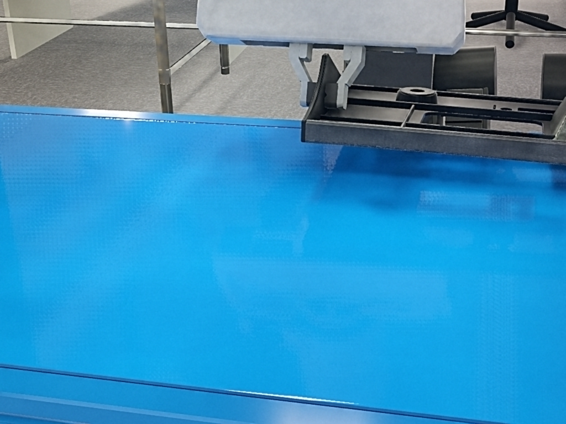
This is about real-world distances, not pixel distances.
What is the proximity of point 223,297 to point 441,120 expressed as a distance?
1086 mm

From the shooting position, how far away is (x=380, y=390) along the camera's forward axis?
42.9 centimetres

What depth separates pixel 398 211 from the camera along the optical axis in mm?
609

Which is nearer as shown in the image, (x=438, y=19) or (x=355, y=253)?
(x=355, y=253)

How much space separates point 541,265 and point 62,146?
1.312ft

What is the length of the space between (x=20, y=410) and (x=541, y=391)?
25.1 centimetres

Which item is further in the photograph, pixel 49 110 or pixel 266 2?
pixel 49 110

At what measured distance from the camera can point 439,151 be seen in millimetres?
602

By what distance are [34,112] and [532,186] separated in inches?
17.68

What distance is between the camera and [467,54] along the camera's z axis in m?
1.464

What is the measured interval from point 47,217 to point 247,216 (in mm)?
137

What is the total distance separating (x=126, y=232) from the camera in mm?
590

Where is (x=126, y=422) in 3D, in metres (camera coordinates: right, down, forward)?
(-0.074, 0.099, 0.424)

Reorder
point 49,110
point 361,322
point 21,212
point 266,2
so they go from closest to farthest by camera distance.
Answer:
1. point 361,322
2. point 21,212
3. point 266,2
4. point 49,110

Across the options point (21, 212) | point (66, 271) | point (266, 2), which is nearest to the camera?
point (66, 271)

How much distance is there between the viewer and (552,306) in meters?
0.493

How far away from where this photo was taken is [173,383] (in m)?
0.438

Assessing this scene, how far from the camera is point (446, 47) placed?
0.642 meters

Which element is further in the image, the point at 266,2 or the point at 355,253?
the point at 266,2

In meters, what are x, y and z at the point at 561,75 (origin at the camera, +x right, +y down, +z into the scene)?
(0.440, -0.216, 1.415)

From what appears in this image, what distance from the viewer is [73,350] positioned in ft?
1.529

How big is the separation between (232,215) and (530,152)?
0.201 metres

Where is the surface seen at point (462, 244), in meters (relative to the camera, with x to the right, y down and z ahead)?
(0.113, 0.020, 0.563)
